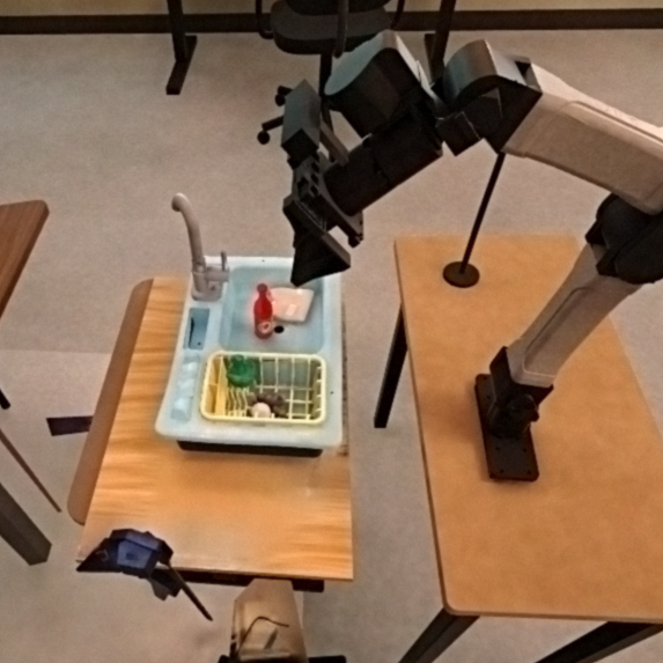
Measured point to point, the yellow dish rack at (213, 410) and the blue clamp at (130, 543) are 9.6 inches apart.
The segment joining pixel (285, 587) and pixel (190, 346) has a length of 24.1 inches.
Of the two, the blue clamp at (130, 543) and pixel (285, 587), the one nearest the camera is the blue clamp at (130, 543).
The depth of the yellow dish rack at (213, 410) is 33.2 inches.
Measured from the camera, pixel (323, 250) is 25.0 inches away.
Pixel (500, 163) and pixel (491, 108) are 20.2 inches apart.
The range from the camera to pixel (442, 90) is 23.3 inches.
